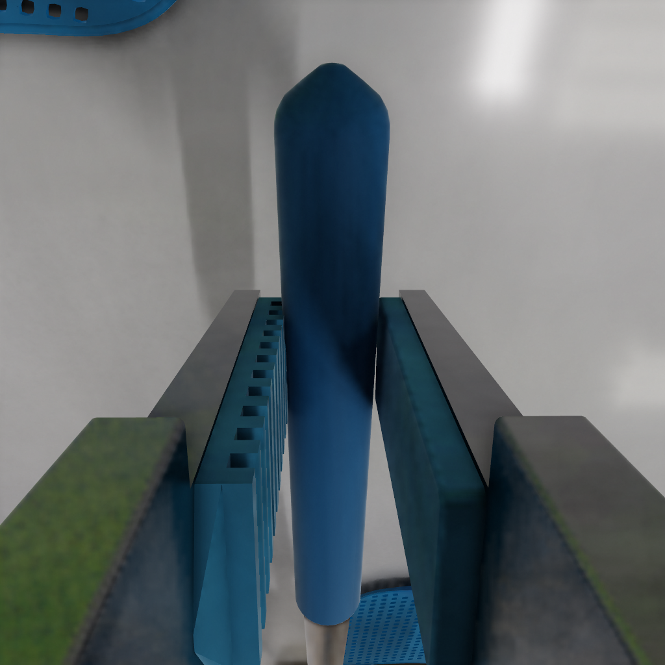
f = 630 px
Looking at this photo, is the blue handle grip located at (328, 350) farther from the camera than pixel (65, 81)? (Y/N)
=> N
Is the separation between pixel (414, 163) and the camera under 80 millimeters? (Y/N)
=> N
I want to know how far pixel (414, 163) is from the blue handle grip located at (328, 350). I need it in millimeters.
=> Roughly 71 millimeters.
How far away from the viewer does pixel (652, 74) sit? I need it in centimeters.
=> About 12.2 centimeters.
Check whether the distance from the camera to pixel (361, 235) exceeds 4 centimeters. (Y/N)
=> Y
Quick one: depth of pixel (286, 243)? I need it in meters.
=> I'd estimate 0.071 meters.
